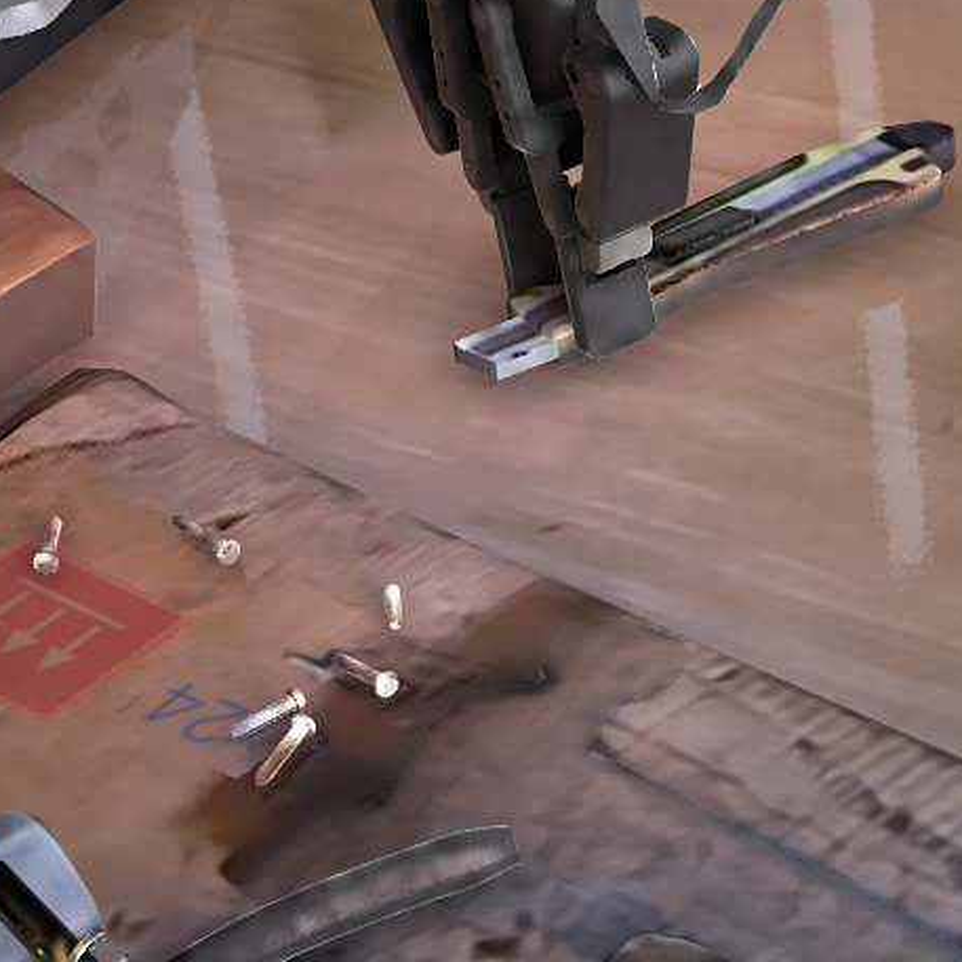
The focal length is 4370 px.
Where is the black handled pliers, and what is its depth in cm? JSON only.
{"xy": [344, 893], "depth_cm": 95.6}
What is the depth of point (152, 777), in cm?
102.3
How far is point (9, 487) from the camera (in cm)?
112.9
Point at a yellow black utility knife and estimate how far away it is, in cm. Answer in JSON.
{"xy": [779, 234], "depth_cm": 118.3}
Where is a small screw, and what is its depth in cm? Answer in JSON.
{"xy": [276, 758], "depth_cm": 101.5}
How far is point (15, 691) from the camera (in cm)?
106.0
